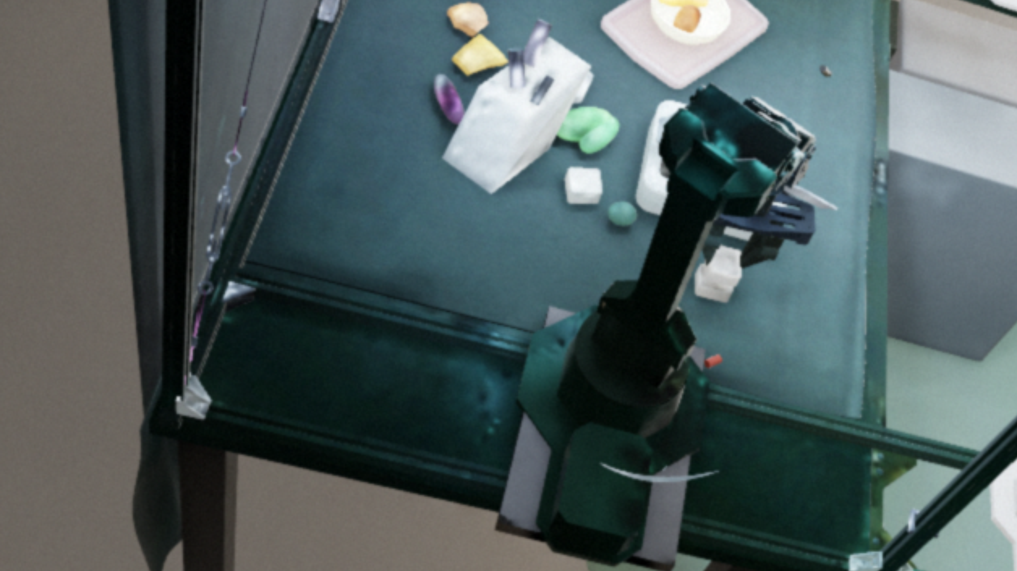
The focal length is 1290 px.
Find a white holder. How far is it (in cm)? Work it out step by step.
Position in the image: (527, 117)
Endpoints: (470, 179), (563, 46)
Apparent size = √((563 − 470)² + (179 − 46)²) = 162 px
True size ≈ 19.3 cm
Distance = focal length × true size / apparent size = 1290 × 19.3 / 162 = 153.7 cm
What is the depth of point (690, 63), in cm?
175.7
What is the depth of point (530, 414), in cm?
134.9
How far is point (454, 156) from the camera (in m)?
1.547
